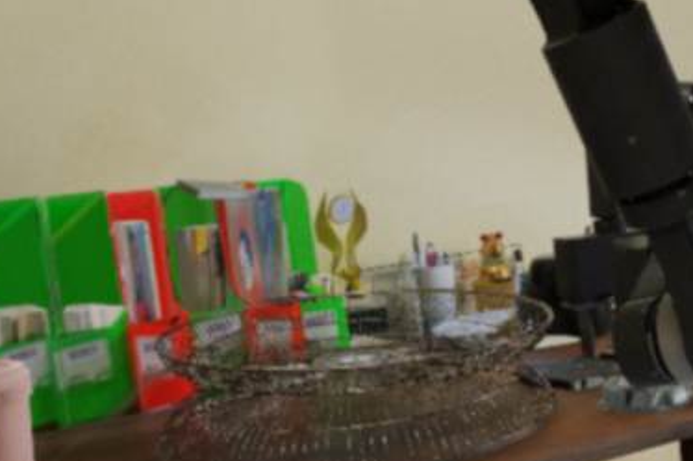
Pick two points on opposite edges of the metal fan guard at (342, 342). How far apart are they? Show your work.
Real size ≈ 48.2 cm
Edge pixels: (159, 358), (549, 326)
Apparent size = √((549 − 159)² + (358 − 326)²) = 391 px
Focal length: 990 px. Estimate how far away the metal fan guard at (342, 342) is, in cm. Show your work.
Depth = focal length × real size ÷ apparent size = 990 × 48.2 ÷ 391 = 122.0 cm
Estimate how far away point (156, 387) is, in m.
1.378
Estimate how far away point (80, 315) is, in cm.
134.3
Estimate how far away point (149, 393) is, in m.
1.371
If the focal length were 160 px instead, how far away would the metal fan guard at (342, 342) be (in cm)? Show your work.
Depth = focal length × real size ÷ apparent size = 160 × 48.2 ÷ 391 = 19.7 cm
